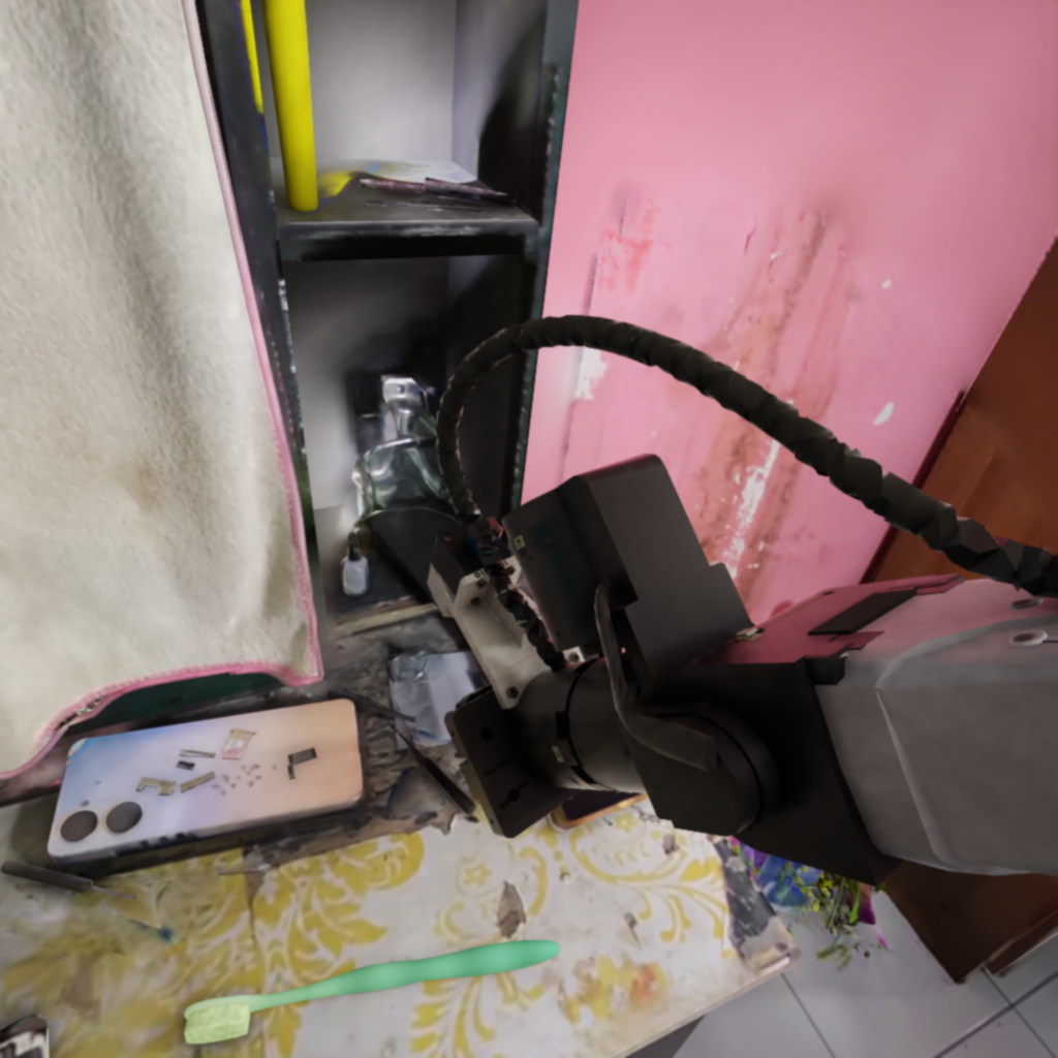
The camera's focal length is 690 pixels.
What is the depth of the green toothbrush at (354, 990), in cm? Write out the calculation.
Physical size ~ 17.6 cm
Edges: (186, 1026), (559, 947)
Size in the image = sqrt((559 - 186)**2 + (1026 - 947)**2) = 381 px
Depth = focal length * physical size / size in the image = 690 * 17.6 / 381 = 31.9 cm
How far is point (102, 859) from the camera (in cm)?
37.1
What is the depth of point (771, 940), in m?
0.376
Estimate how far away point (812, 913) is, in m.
0.984
